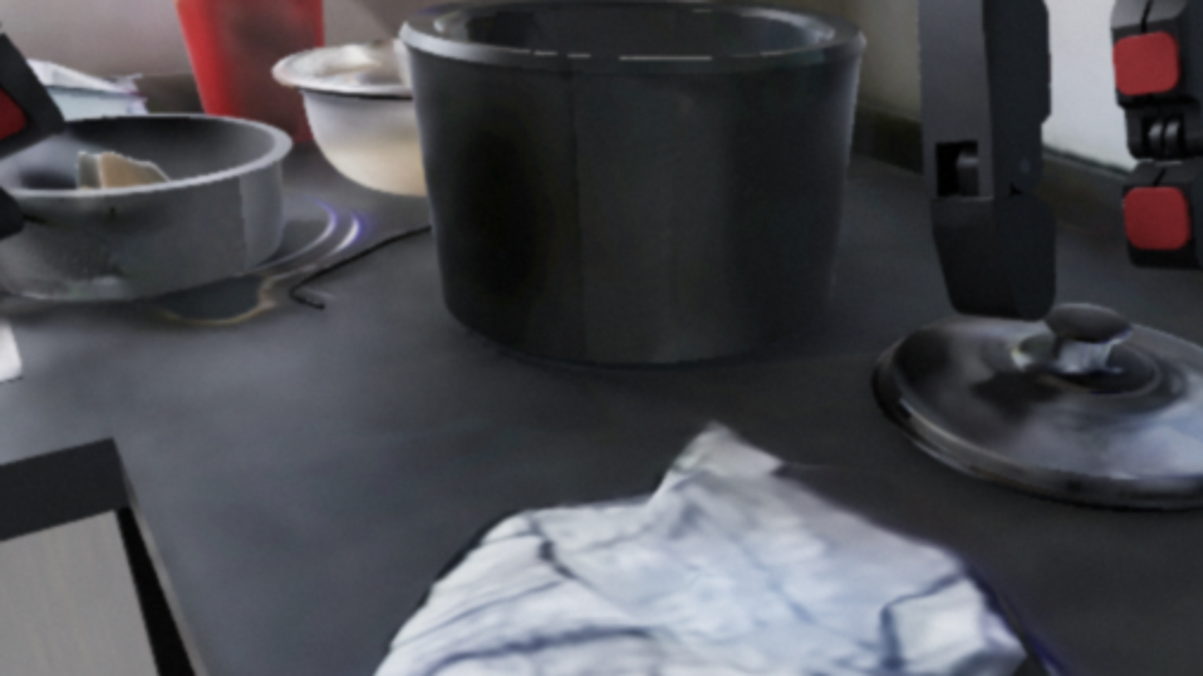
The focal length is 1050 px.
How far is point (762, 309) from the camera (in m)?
0.53
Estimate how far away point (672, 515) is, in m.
0.40
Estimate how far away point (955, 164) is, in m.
0.44
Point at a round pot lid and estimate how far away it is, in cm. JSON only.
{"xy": [983, 387], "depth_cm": 48.2}
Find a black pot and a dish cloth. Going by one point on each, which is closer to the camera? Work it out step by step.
Black pot: pixel (618, 188), depth ≈ 47.8 cm
Dish cloth: pixel (888, 653), depth ≈ 34.1 cm
Compare the depths: 34.1 < 47.8
Closer: dish cloth
